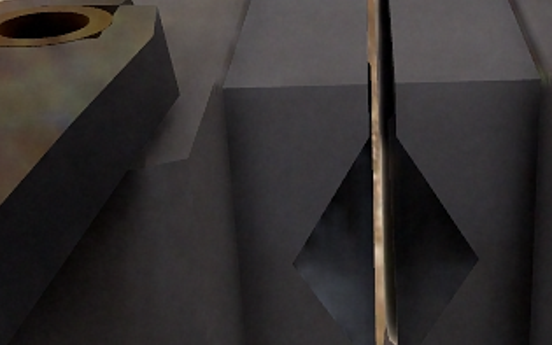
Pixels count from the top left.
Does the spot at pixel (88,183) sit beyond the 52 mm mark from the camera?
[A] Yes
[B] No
B
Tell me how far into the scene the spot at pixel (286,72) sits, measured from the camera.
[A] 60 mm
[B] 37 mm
A
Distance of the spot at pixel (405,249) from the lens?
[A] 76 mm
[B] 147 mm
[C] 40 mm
A
